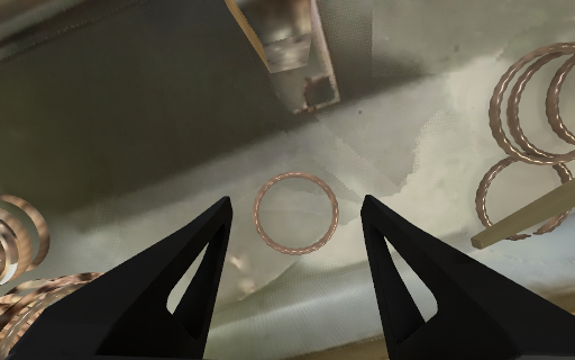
> Distance between end-effector fingertips and the ring at 523,143?
The ring at 523,143 sits 133 mm from the gripper's fingertips.
> In the direction the gripper is pointing, how far off is the copper ring at 316,179?
The copper ring at 316,179 lies ahead of the gripper tips, along the gripper axis, by 19 mm.
> Lateral offset direction of the copper ring at 316,179 relative to the TCP: left or right?
With respect to the fingers, the copper ring at 316,179 is located on the right.
> Quick one: is the spot at pixel 449,126 leftward of the tool tip? Reply YES or NO.
NO
> What's the approach distance from the fingertips to the spot at pixel 166,2?
Projected onto the approach axis, the distance from the fingertips to the spot at pixel 166,2 comes to 79 mm.
> Need the left-right offset of the spot at pixel 166,2 wrt the fingertips.
The lateral move that lines the hand up with the spot at pixel 166,2 is 79 mm left.
